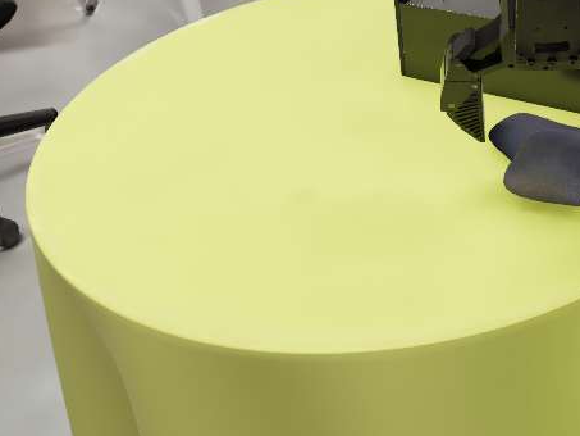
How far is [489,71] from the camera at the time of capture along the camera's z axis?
0.68m

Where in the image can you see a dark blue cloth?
[572,173]

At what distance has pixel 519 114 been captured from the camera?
0.84 m

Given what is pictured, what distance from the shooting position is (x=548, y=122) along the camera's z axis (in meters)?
0.82

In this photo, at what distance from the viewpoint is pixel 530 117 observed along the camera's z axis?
83.4cm
